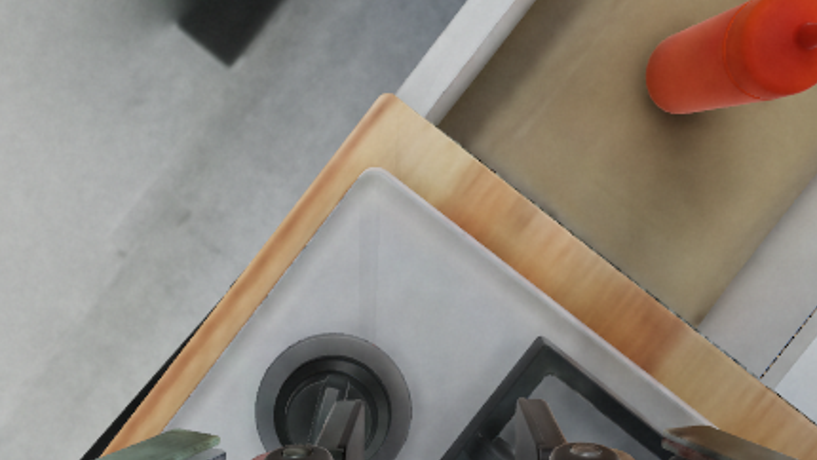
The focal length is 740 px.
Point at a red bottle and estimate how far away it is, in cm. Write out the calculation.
Pixel: (736, 57)
Edge pixels: (727, 10), (758, 102)
Apparent size = sqrt((758 - 727)^2 + (102 - 10)^2) = 97 px
Actual size: about 3.3 cm
Depth = focal length * actual size / apparent size = 740 * 3.3 / 97 = 25.2 cm
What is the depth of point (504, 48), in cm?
31.2
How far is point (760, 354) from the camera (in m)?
0.270
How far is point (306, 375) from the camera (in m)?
0.225
